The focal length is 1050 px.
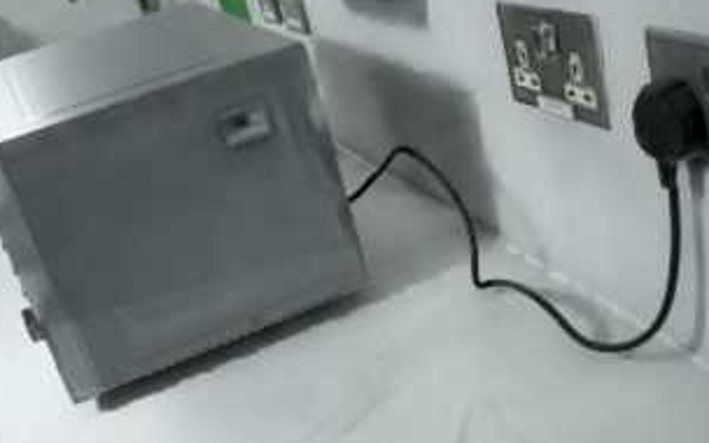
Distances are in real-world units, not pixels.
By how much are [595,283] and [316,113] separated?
0.28 m

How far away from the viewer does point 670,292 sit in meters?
0.72

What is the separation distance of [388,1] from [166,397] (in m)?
0.47

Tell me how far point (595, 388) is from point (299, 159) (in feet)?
1.08

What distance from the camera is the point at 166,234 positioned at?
900mm

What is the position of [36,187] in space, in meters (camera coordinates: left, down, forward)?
(0.256, -0.027, 0.851)

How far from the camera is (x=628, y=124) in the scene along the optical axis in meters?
0.74

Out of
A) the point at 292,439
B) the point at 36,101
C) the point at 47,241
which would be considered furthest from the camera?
the point at 36,101

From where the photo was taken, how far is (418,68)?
1081mm

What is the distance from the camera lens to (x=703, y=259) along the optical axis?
0.71 meters

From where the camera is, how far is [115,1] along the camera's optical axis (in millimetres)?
2206

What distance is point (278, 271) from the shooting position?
3.106 feet

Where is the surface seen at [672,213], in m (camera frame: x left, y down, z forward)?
(-0.212, -0.005, 0.693)

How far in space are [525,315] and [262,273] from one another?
23.8cm

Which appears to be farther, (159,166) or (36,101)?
(36,101)

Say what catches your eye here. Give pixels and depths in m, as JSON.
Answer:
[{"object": "grey microwave", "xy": [218, 187], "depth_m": 0.905}]

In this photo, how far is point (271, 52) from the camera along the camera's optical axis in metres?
0.90

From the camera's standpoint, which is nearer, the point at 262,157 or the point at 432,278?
the point at 262,157
